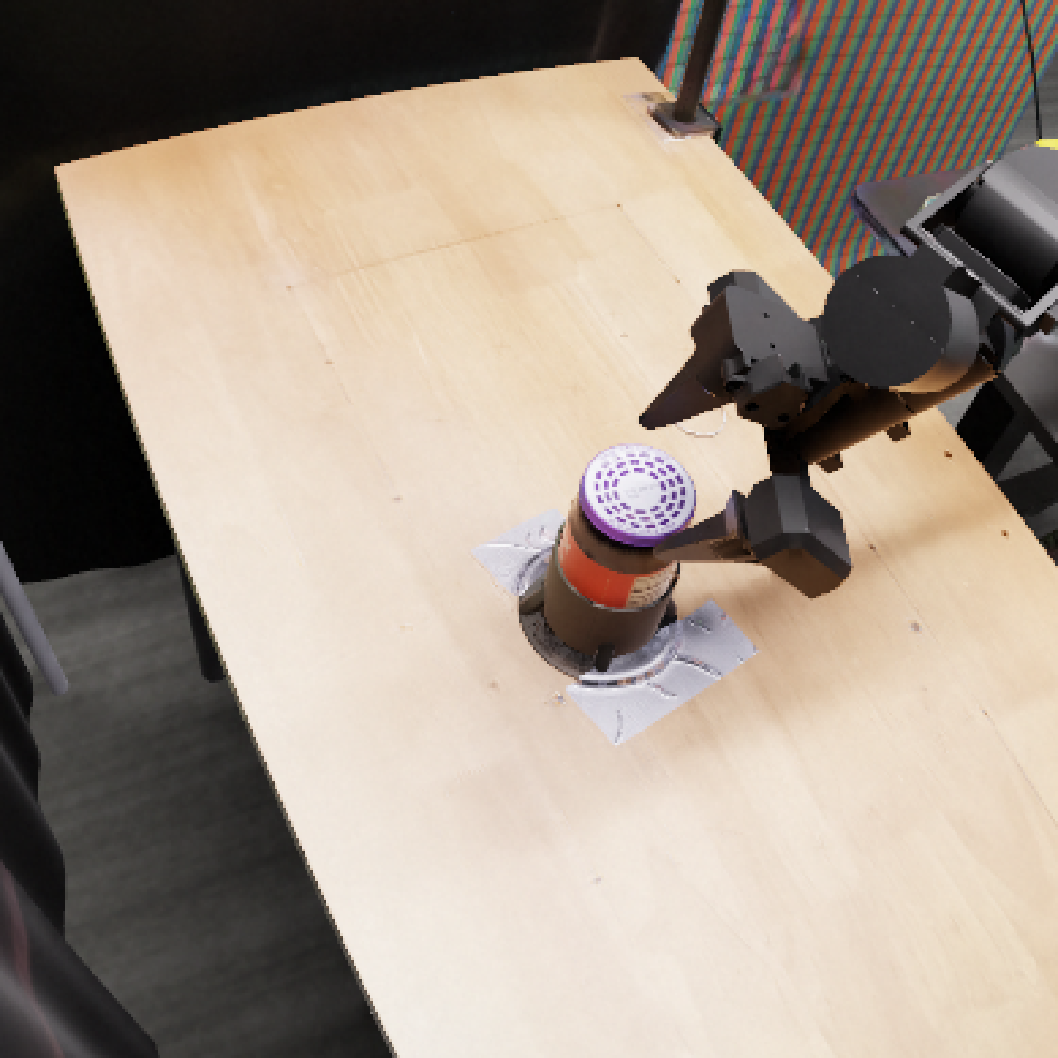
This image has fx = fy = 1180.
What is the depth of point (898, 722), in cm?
77.1
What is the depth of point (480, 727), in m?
0.715
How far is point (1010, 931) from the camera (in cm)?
70.3
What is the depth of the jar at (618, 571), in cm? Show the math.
Physical size ~ 6.8 cm
Opposite edges: (563, 531), (655, 598)
Size in pixels = sqrt((655 - 563)**2 + (598 - 531)**2) = 114 px
Depth = focal length * physical size / size in pixels = 1180 * 6.8 / 114 = 70.4 cm
